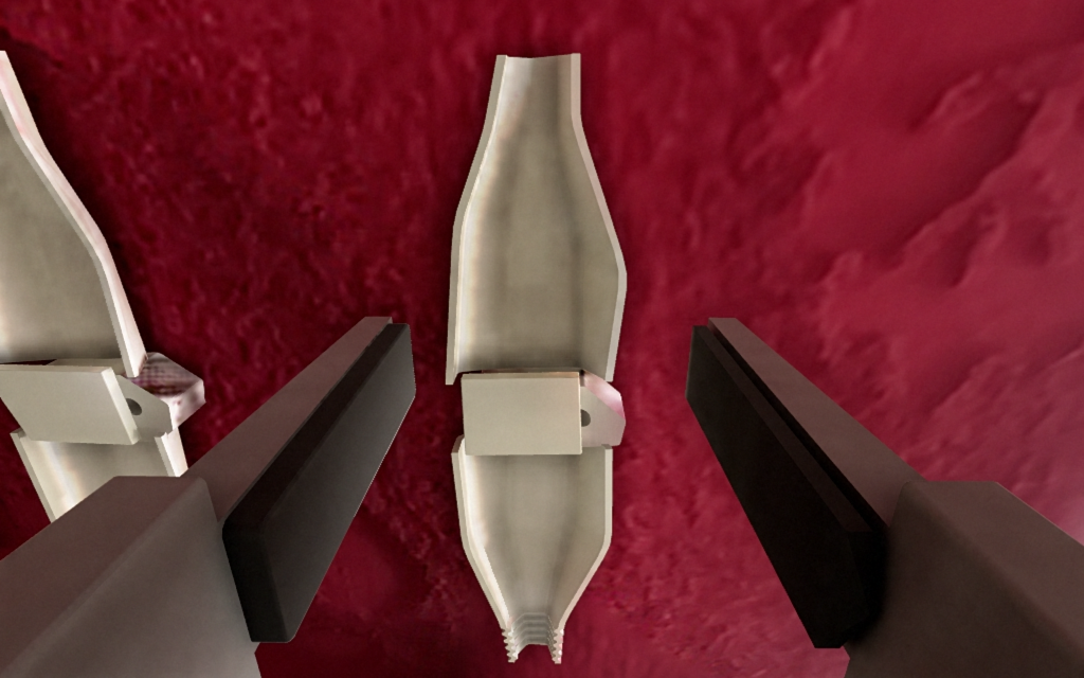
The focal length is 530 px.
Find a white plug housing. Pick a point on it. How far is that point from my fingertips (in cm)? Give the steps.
Where the fingertips would meet: at (549, 359), depth ≈ 8.3 cm
White plug housing: at (534, 502), depth ≈ 11.9 cm
Forward = object depth - fingertip depth = 11.9 - 8.3 = 3.6 cm
Right of the fingertips ≈ -0.3 cm
Down from the fingertips ≈ 3.4 cm
Distance = sqrt(forward^2 + right^2 + down^2) = sqrt(3.6^2 + (-0.3)^2 + 3.4^2) = 5.0 cm
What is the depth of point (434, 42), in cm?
8.9
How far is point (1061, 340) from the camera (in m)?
0.10
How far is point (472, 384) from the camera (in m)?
0.10
